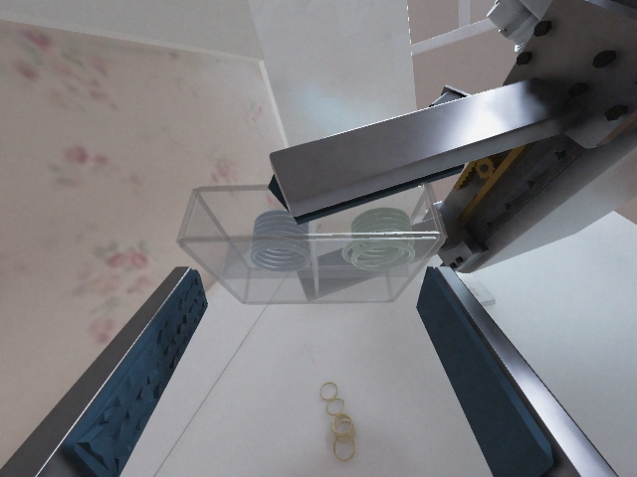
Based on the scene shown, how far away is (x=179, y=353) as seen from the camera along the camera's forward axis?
0.252ft

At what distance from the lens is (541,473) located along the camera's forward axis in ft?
0.149

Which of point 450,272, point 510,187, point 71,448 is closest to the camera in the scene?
point 71,448

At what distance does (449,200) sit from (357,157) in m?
0.116

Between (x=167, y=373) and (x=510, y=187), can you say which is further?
(x=510, y=187)

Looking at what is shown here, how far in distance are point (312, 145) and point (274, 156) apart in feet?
0.036

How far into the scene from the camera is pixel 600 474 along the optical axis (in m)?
0.040

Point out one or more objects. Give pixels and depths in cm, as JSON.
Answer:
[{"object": "small clear plastic box", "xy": [398, 226], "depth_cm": 6.5}]

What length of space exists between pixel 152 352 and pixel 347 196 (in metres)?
0.064

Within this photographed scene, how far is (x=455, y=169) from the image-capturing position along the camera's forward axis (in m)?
0.073

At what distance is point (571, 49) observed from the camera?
0.072 meters

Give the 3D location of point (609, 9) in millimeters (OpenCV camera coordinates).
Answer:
(73, -58, 63)

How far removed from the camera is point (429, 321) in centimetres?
8.7

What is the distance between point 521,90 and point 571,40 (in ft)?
0.050

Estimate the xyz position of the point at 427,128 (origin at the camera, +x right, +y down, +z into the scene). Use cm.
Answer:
(3.1, -3.1, 7.0)

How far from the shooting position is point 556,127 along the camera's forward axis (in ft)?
0.246

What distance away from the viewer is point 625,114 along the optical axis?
66 millimetres

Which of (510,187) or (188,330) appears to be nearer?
(188,330)
